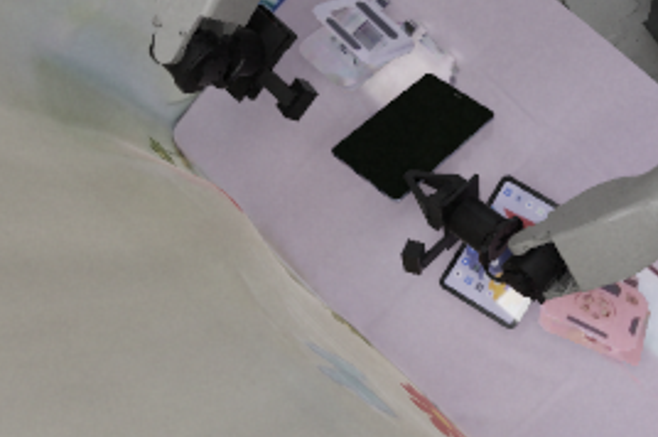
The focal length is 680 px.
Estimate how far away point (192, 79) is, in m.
0.656
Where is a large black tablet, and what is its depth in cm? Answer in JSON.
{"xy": [418, 121], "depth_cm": 98.5}
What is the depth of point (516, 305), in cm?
101.7
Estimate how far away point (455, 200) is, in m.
0.845
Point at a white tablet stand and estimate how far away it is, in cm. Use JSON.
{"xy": [349, 62], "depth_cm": 113.0}
